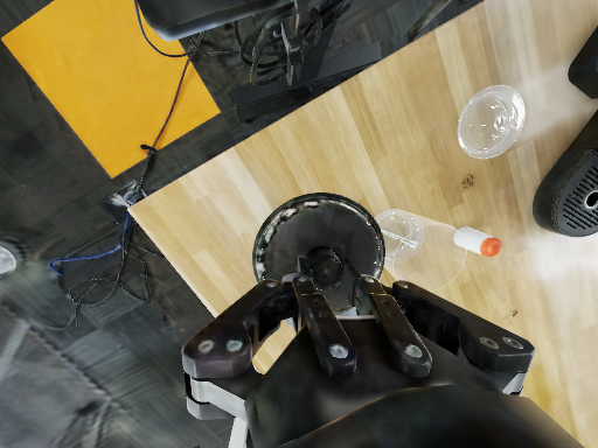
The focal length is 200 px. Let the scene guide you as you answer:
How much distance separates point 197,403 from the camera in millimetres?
73

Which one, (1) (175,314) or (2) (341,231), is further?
(1) (175,314)

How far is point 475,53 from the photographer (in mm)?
267

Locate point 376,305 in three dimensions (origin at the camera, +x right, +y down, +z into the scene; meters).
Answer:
(0.036, 0.038, 0.095)

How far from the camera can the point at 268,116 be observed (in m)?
0.935

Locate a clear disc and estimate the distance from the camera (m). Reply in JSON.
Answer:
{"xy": [485, 118], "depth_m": 0.274}

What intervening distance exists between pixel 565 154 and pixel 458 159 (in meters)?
0.162

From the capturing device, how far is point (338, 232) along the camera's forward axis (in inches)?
6.81

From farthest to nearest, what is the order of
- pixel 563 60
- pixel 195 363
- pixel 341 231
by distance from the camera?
1. pixel 563 60
2. pixel 341 231
3. pixel 195 363

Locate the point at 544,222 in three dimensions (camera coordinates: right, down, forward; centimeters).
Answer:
(38.8, -0.3, 32.2)

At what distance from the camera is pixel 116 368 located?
1.252 metres

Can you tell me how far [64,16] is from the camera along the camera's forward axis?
2.614 ft

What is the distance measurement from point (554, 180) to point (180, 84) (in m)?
1.177

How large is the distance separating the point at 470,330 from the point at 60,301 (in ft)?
5.773

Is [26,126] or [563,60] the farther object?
[26,126]

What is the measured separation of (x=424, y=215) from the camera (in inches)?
12.70

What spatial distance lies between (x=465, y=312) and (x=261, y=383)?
0.326 feet

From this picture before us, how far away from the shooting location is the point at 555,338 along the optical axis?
16.19 inches
